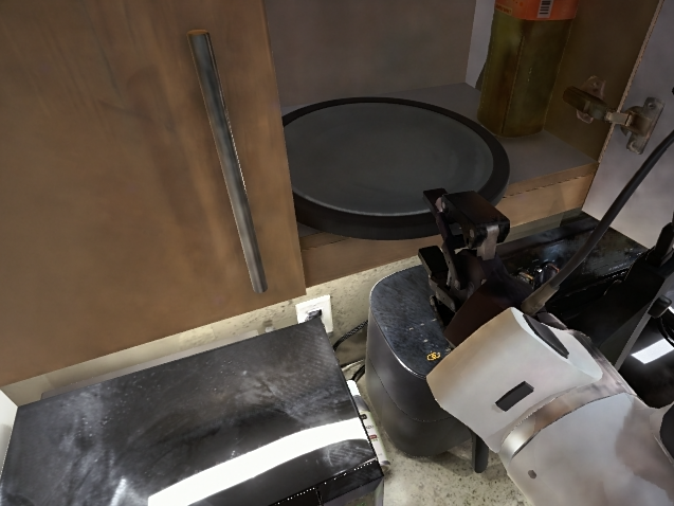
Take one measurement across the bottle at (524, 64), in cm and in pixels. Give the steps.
Physical size: about 9.1 cm
Opposite edges: (486, 59), (558, 70)
Size in the image = sqrt((558 - 486)^2 + (70 - 59)^2) = 73 px
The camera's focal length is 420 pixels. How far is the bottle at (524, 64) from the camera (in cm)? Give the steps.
Depth = focal length * physical size / size in the image = 420 * 9.1 / 73 = 52.4 cm
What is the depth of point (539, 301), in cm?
26.0
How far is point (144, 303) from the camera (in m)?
0.350
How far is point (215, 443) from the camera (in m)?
0.611
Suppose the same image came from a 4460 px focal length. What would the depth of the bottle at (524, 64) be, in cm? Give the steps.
Depth = focal length * physical size / size in the image = 4460 * 9.1 / 73 = 556.0 cm
